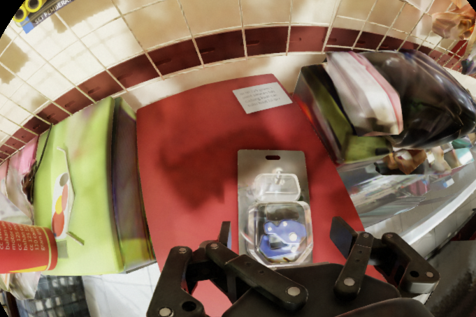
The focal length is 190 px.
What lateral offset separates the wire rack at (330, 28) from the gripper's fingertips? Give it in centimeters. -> Roughly 6.3 centimeters to the right for the wire rack at (330, 28).
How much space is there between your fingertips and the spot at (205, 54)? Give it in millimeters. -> Estimated at 192 millimeters.
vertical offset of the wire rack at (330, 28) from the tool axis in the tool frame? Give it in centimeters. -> In the tool frame, the vertical correction needed to align with the wire rack at (330, 28) is 20.3 centimeters up.
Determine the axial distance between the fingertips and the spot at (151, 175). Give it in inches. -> 2.0 inches more.
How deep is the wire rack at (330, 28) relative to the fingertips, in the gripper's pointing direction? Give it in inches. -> About 1.1 inches.
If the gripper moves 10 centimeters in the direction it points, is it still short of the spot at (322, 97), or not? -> No
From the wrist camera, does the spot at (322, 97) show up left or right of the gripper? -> The answer is right.
